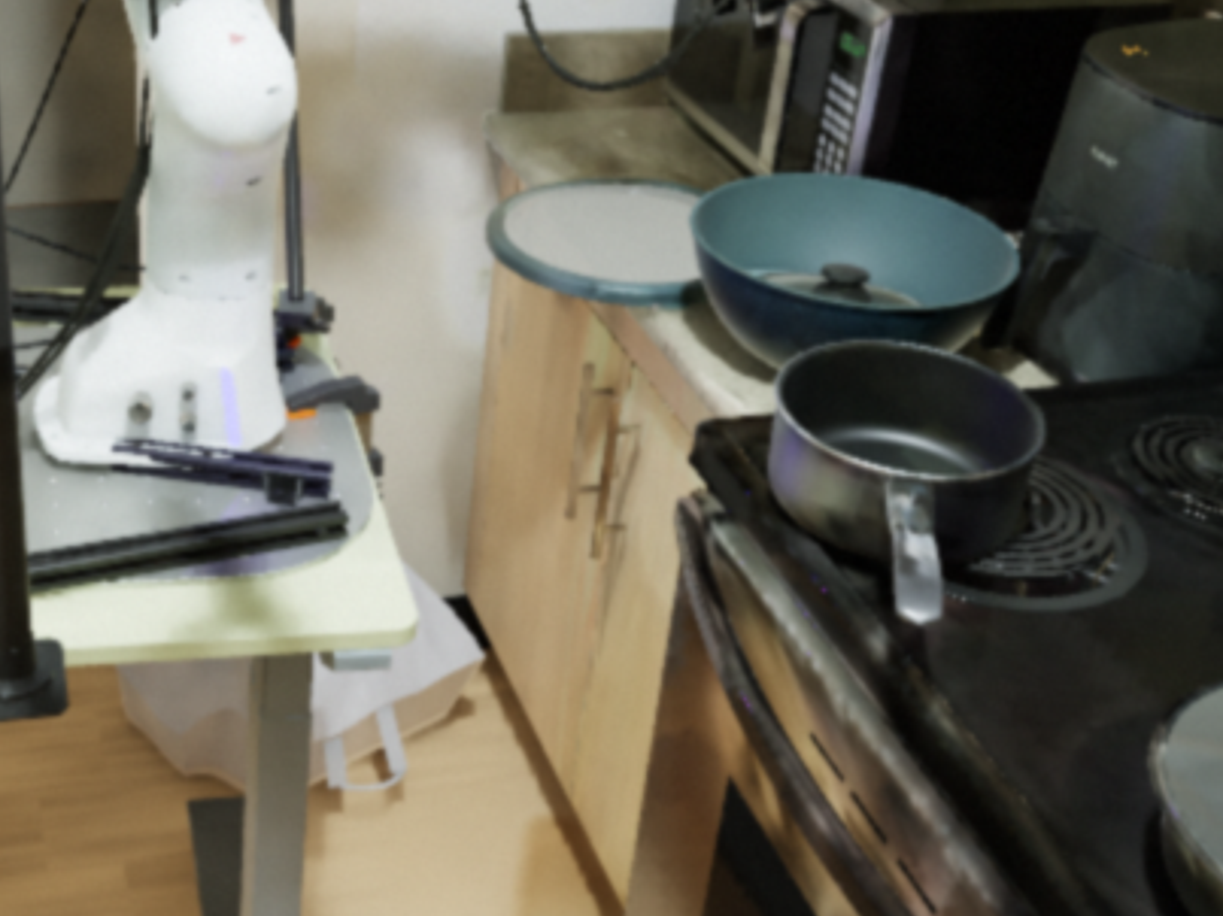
Who's closer to the camera, the black frying pan at <1221, 911> or the black pot at <942, 453>?
Answer: black frying pan
Width of the black pot at <942, 453> please. Report lengths in millimeters.
Answer: 207
Work out how far the black frying pan at <1221, 911> is from the black pot at <942, 453>. Report lengths in millimeters.
Answer: 517
